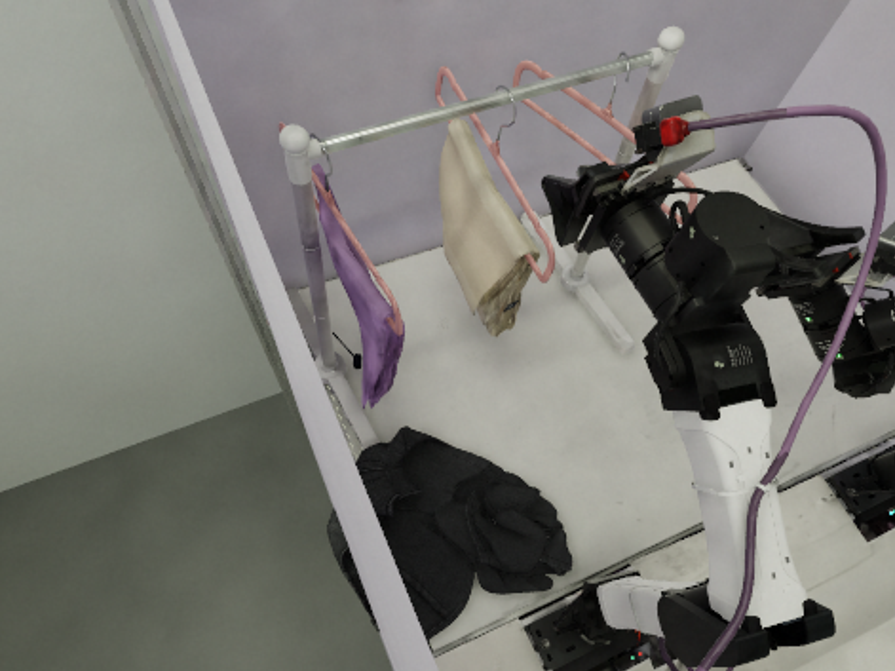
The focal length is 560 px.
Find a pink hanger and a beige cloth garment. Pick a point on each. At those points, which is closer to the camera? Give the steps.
Pink hanger: pixel (493, 149), depth ~ 73.3 cm
Beige cloth garment: pixel (466, 187), depth ~ 81.2 cm
Comparison: 73.3 < 81.2
Closer to the camera: pink hanger
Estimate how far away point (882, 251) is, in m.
0.589
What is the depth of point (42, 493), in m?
1.657
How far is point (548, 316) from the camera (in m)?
1.148
